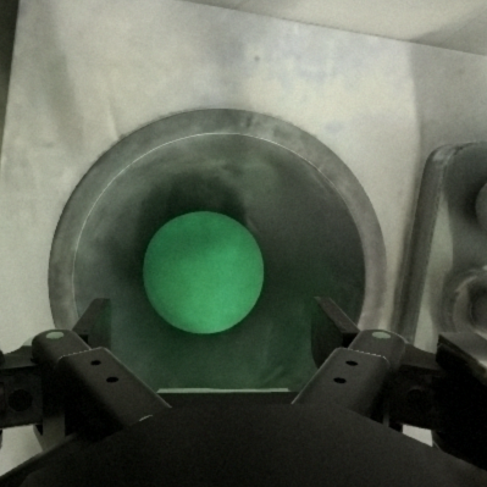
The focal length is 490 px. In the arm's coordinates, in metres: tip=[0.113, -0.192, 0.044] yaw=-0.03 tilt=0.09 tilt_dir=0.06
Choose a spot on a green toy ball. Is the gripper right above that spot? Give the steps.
Green toy ball: pixel (199, 283)
Where the gripper would land: (196, 283)
Gap right in the image ≈ 0.002 m
Gap up in the image ≈ 0.000 m
Image right, in the arm's axes = (cos(yaw), sin(yaw)) = (cos(-0.03), sin(-0.03)) = (1.000, -0.030)
Image up, in the arm's axes = (-sin(yaw), cos(yaw)) = (0.030, 1.000)
Move = gap right × image right + gap up × image up = 0.002 × (1.000, -0.030) + 0.000 × (0.030, 1.000) = (0.002, 0.000) m
New position = tip + move = (0.113, -0.192) + (0.002, 0.000) = (0.115, -0.192) m
Length of the move = √(0.002² + 0.000²) = 0.002 m
Lined up (within 0.02 m)? 0.002 < 0.02, so yes
